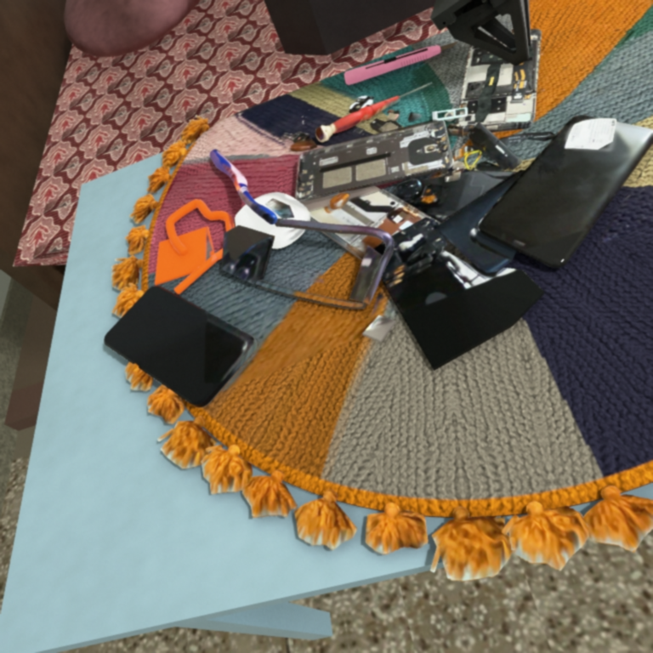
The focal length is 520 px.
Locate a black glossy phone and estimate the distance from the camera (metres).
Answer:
(603, 165), 0.413 metres

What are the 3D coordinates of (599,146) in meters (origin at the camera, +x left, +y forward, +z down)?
(-0.222, 0.424, -0.147)

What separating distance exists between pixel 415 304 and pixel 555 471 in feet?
0.506

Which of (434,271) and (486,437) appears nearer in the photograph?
(486,437)

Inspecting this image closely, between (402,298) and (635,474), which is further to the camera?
(402,298)

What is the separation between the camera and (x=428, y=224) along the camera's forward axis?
43.7 cm

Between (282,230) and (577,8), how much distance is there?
0.390 m

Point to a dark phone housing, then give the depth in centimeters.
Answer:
[385,150], 51.0 centimeters

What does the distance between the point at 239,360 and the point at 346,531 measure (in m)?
0.163

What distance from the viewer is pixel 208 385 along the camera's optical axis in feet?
1.386

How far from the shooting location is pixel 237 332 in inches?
17.42

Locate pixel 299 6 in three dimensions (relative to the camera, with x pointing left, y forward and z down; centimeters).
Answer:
(4.0, 78.4, -48.2)

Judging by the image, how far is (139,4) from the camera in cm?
104.8

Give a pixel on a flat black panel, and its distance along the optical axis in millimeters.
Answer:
(447, 304), 396 millimeters

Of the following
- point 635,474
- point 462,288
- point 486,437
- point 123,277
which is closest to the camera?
point 635,474

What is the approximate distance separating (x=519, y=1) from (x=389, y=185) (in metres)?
0.187

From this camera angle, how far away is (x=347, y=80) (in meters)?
0.585

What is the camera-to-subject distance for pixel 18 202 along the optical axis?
0.973m

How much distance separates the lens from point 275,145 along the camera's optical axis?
22.73 inches

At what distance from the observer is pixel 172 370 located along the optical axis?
1.454ft
